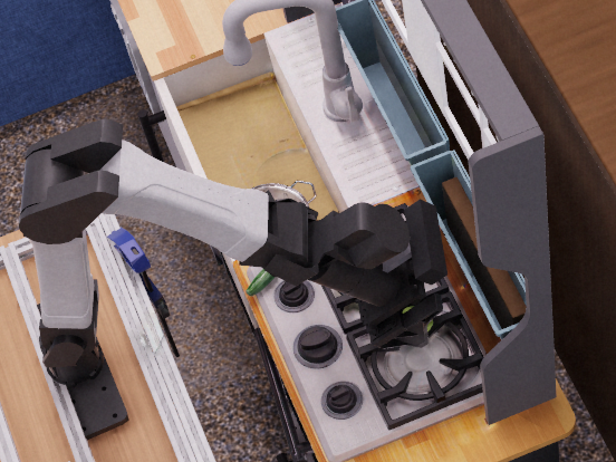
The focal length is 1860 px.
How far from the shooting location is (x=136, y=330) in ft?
7.382

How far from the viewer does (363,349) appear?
217.3 cm

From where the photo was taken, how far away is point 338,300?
2.213 metres

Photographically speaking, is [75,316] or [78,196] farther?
[75,316]

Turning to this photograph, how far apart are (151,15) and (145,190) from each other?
0.698 metres

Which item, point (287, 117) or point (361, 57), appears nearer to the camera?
point (361, 57)

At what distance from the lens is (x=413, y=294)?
6.736 feet

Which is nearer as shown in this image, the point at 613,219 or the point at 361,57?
the point at 613,219

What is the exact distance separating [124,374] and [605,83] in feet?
2.186

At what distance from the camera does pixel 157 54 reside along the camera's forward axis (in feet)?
8.187

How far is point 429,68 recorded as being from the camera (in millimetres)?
2086

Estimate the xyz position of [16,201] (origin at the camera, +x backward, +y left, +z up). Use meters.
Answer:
(-3.055, 0.481, 0.049)

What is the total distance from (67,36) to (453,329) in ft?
3.529

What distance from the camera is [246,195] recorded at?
1958mm

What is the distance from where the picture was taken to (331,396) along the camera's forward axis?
84.30 inches

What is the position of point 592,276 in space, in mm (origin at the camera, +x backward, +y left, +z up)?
(-2357, -360, -57)

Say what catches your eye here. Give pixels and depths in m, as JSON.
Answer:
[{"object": "oven door", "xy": [270, 365], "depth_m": 2.277}, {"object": "tap lever", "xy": [343, 106], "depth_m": 2.336}, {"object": "stove knob", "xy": [317, 352], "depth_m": 2.187}, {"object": "faucet", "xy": [240, 55], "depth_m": 2.273}]

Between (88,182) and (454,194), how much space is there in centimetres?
48.2
